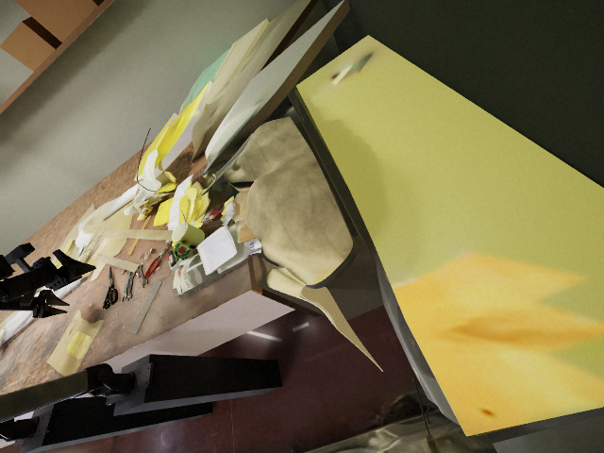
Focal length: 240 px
The Euclidean distance from the newspaper near 192,274 to the long flat strip near 141,234 measures 56.2 cm.
From where the picture was taken, the newspaper near 192,274 is about 88.0 cm away.
Relative to the camera, the draped tan sheet near 305,247 sits at a depth of 66.5 cm.
Looking through the camera, the spiral notepad near 220,254 is about 85.4 cm away.
For the long flat strip near 141,234 versus the surface at 322,260, the deeper object is the long flat strip near 141,234.
In the depth comparison of the surface at 120,121 and the surface at 49,25, the closer one is the surface at 49,25.
